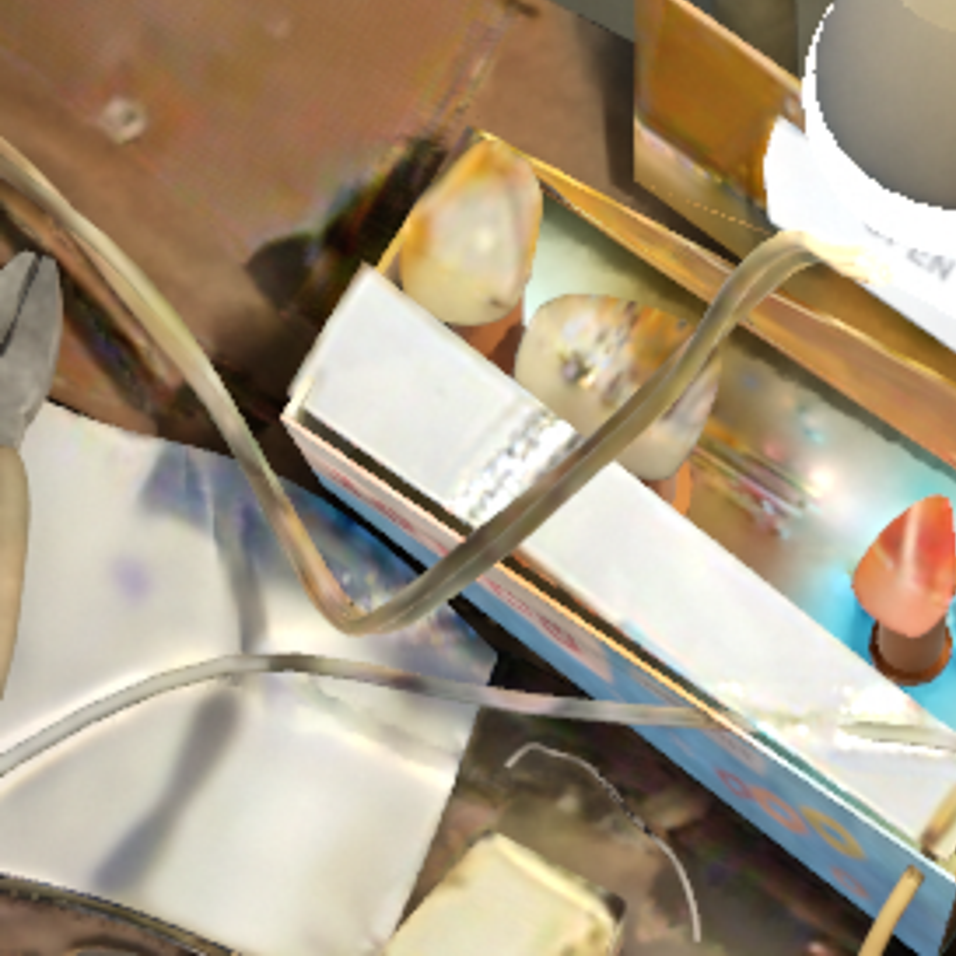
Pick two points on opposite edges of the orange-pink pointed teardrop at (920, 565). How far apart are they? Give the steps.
True span ≈ 2.3 cm
Opposite edges: (876, 536), (954, 588)
Apparent span = √((954 - 876)² + (588 - 536)²) = 94 px
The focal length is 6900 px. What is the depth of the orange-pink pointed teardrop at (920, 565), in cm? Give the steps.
Depth = focal length · true span / apparent span = 6900 · 2.3 / 94 = 168.8 cm
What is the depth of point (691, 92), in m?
1.678
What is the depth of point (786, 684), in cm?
160.2
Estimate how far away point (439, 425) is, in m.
1.628
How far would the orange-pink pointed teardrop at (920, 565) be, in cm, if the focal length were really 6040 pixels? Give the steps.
Depth = focal length · true span / apparent span = 6040 · 2.3 / 94 = 147.8 cm
